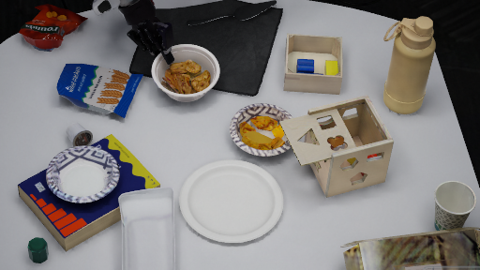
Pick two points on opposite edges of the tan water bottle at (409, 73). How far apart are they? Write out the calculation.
Actual size ≈ 8.9 cm
Edges: (389, 69), (428, 77)
Apparent size = sqrt((428 - 389)^2 + (77 - 69)^2) = 40 px
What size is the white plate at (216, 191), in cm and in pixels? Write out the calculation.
Actual size ≈ 22.2 cm
Edges: (179, 201), (282, 201)
Apparent size = 282 - 179 = 103 px
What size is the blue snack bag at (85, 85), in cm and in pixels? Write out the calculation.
Actual size ≈ 17.3 cm
Edges: (59, 79), (133, 96)
Apparent size = sqrt((133 - 59)^2 + (96 - 79)^2) = 76 px
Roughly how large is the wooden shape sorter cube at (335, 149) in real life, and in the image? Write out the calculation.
Actual size ≈ 20.7 cm
Edges: (300, 165), (386, 128)
Apparent size = sqrt((386 - 300)^2 + (165 - 128)^2) = 94 px
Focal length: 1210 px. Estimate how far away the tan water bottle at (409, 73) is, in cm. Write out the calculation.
Distance from the camera = focal length * actual size / apparent size = 1210 * 8.9 / 40 = 269.2 cm
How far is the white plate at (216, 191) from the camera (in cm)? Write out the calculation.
Distance from the camera = focal length * actual size / apparent size = 1210 * 22.2 / 103 = 260.8 cm
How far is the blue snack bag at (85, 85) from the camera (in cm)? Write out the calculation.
Distance from the camera = focal length * actual size / apparent size = 1210 * 17.3 / 76 = 275.4 cm
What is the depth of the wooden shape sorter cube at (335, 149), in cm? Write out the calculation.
Distance from the camera = focal length * actual size / apparent size = 1210 * 20.7 / 94 = 266.5 cm
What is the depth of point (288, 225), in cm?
257.9
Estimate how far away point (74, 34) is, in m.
2.92
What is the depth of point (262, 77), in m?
2.84
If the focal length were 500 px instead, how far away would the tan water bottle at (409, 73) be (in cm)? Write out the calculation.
Distance from the camera = focal length * actual size / apparent size = 500 * 8.9 / 40 = 111.2 cm
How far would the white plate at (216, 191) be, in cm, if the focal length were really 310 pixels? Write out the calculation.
Distance from the camera = focal length * actual size / apparent size = 310 * 22.2 / 103 = 66.8 cm
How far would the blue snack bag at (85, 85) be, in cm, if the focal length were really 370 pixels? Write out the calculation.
Distance from the camera = focal length * actual size / apparent size = 370 * 17.3 / 76 = 84.2 cm
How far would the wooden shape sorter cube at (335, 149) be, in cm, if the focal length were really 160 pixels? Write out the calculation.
Distance from the camera = focal length * actual size / apparent size = 160 * 20.7 / 94 = 35.2 cm
